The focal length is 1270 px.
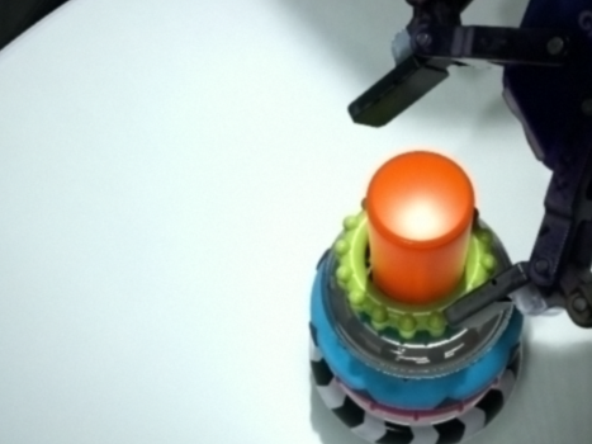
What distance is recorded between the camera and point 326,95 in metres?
0.72

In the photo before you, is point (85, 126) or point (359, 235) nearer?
point (359, 235)

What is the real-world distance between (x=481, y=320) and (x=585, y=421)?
18.4cm

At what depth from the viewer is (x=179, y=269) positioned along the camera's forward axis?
68.0cm

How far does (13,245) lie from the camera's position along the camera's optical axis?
693 millimetres

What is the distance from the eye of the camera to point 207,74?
728mm

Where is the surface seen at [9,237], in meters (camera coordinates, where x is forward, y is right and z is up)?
(0.695, -0.157, -0.009)

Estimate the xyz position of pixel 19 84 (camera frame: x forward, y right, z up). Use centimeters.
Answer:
(73.4, -16.0, 8.0)

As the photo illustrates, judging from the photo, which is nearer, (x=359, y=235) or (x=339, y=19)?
(x=359, y=235)

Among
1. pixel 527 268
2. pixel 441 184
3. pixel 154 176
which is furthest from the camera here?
pixel 154 176

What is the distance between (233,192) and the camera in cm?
69.6

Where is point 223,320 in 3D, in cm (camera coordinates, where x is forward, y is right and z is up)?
(66.6, -3.8, -5.2)

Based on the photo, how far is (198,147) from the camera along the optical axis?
0.71m

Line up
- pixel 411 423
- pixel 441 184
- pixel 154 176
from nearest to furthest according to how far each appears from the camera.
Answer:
pixel 441 184, pixel 411 423, pixel 154 176

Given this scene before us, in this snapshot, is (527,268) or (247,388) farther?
(247,388)

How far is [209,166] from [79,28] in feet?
0.41

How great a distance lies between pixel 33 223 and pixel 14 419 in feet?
0.36

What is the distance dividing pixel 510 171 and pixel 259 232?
0.455 ft

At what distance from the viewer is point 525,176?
0.69 meters

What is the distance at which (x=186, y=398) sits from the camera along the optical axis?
2.134 feet

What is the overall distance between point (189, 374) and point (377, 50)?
215 millimetres

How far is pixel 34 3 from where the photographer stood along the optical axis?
58.77 inches

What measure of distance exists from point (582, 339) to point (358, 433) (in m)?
0.13
